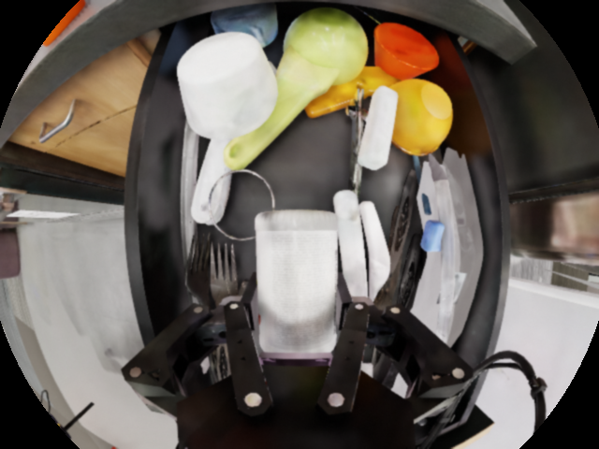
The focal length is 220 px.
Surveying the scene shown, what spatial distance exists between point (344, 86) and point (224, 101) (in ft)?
0.374

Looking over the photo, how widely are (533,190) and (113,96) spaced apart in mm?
460

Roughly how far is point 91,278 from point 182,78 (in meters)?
1.461

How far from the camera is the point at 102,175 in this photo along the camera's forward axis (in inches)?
15.56

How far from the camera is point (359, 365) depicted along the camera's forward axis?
63mm

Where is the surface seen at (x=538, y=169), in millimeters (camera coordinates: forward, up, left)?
(98, 47, -204)

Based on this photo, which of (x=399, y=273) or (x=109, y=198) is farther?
(x=109, y=198)

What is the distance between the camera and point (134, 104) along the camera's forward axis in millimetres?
194

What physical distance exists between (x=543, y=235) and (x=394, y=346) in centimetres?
16.7

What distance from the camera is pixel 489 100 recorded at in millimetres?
138

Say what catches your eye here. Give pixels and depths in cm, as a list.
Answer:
- fork (222, 291): 17.3 cm
- white bottle (287, 309): 11.1 cm
- can opener (385, 106): 13.8 cm
- light blue block (430, 227): 13.7 cm
- white cup (215, 65): 10.6 cm
- yellow green utensil (313, 42): 12.8 cm

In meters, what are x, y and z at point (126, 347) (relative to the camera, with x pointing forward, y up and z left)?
(0.850, -0.734, 1.029)

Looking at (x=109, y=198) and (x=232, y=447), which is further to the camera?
(x=109, y=198)

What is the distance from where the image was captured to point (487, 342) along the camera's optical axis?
114mm

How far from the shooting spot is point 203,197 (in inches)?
6.20

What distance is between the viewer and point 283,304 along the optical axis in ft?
0.368

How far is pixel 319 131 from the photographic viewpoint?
17.9 centimetres

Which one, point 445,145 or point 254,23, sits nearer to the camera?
point 254,23
